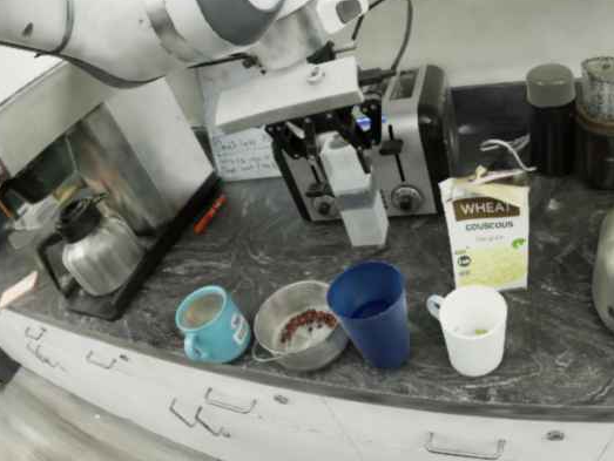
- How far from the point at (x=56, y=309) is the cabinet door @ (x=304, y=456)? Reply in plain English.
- Around 659 millimetres, point to point.
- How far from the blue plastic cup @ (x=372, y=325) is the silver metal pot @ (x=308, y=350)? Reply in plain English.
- They're about 109 millimetres apart.
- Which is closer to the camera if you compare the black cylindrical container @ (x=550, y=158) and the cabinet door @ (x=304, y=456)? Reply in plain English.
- The black cylindrical container sits closer.
